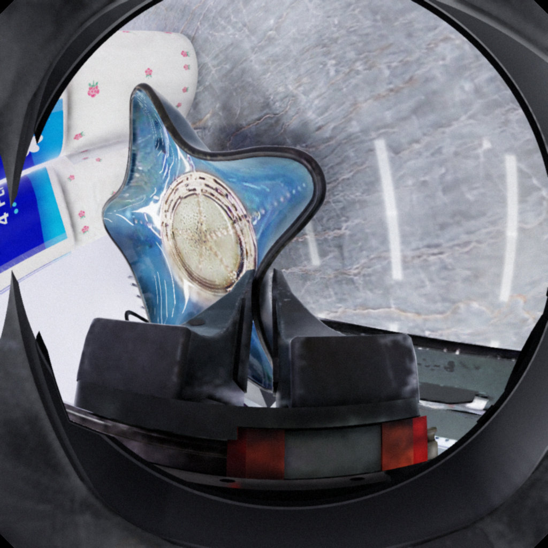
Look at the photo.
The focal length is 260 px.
Estimate how far the surface at 295,46 lies from the surface at 81,132 in the physical scene.
A. 7.7 centimeters B. 15.9 centimeters
B.
Would you say the surface at 295,46 sits under 7 centimeters away from the camera?
A. No B. Yes
A.
Work out how far the surface at 81,132 is from the camera's viewpoint.
A. 24.3 centimeters B. 13.4 centimeters
B.
